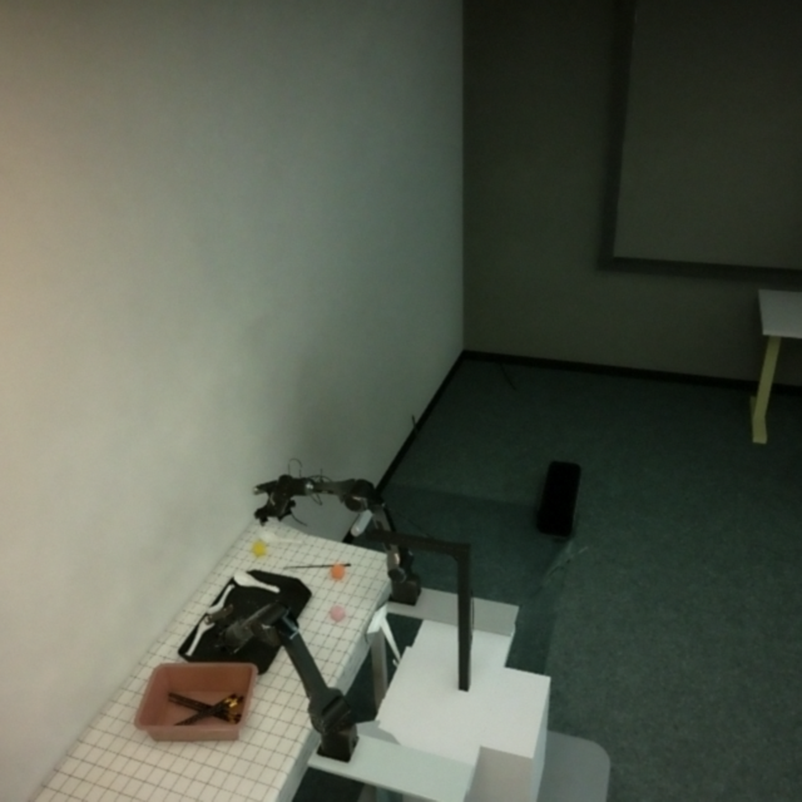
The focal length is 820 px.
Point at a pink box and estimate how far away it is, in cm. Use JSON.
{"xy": [191, 676], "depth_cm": 235.8}
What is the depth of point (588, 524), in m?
4.155
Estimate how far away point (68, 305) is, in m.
1.992
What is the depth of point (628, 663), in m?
3.355
